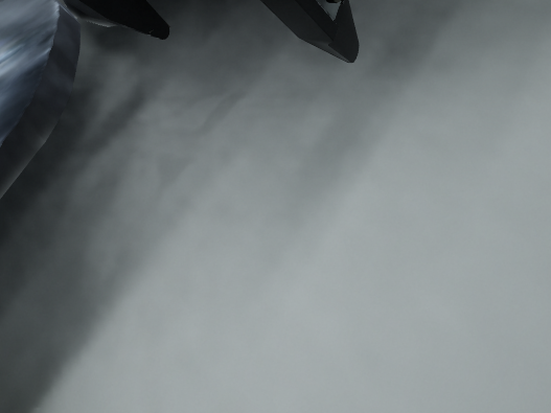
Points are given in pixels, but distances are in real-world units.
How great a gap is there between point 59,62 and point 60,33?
0.74 inches

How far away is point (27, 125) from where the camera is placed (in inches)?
7.27

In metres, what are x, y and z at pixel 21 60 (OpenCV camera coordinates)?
(-0.112, -0.064, 0.220)

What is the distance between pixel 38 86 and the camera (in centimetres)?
19.5

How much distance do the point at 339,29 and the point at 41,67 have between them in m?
0.123

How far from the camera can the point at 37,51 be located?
0.218 metres

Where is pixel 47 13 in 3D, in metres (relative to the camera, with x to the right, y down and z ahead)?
(-0.110, -0.093, 0.241)

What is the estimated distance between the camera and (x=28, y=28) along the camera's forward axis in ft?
0.789

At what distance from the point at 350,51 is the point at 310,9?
0.144ft

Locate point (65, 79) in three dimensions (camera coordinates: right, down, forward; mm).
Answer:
(-89, -53, 212)

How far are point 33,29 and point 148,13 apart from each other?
0.183 feet

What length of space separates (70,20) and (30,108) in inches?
2.94

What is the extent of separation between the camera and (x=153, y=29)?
0.237 metres

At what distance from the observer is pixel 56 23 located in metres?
0.228

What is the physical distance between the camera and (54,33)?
0.222 metres

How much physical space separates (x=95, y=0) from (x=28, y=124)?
6.3 centimetres

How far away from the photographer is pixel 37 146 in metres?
0.186

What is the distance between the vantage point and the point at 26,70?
21.0cm
